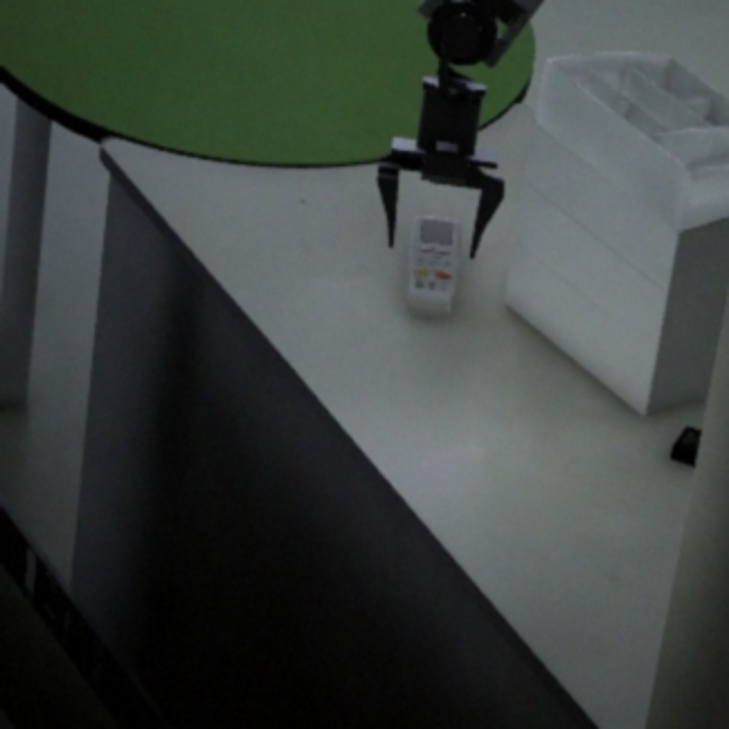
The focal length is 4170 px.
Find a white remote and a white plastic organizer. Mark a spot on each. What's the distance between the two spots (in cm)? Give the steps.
White remote: pixel (439, 266), depth ≈ 399.4 cm
White plastic organizer: pixel (626, 165), depth ≈ 378.9 cm
Difference in the image plane ≈ 19.7 cm
Depth difference = 399.4 − 378.9 = 20.5 cm
Total distance = √(difference in the image plane² + depth difference²) = √(19.7² + 20.5²) = 28.4 cm
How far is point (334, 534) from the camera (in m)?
3.861
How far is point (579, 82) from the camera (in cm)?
389.0
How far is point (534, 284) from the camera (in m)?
3.949
